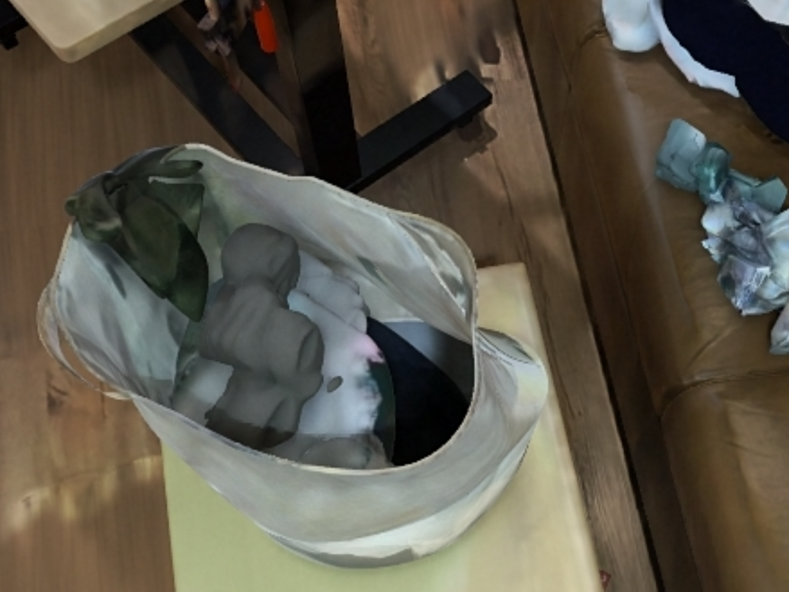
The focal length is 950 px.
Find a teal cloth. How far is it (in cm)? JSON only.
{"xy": [680, 168], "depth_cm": 130.7}
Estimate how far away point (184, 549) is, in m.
1.134
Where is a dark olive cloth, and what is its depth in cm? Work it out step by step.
Pixel: (157, 243)
Opposite edges: (128, 266), (196, 183)
Apparent span = √((196 − 128)² + (266 − 183)²) = 107 px
True span ≈ 11.0 cm
Distance = focal length × true span / apparent span = 950 × 11.0 / 107 = 97.7 cm
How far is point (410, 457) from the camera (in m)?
1.077
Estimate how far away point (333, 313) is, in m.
1.055
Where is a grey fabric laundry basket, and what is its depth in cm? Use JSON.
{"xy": [505, 398], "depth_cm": 95.3}
